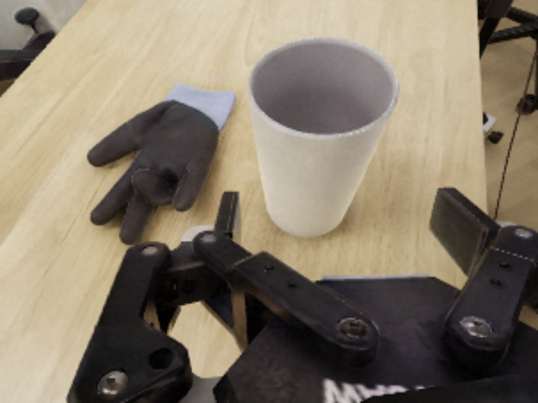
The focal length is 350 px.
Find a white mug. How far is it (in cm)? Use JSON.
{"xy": [306, 130], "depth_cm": 28.0}
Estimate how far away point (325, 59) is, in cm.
23.0
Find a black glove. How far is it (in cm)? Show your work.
Position in the image: (164, 169)
Endpoints: (90, 214), (232, 109)
Size in the image = sqrt((232 - 90)^2 + (214 - 109)^2) = 177 px
Actual size: about 17.1 cm
Depth = focal length * actual size / size in the image = 350 * 17.1 / 177 = 33.8 cm
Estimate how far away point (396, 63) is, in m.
0.40
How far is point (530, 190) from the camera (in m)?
1.08
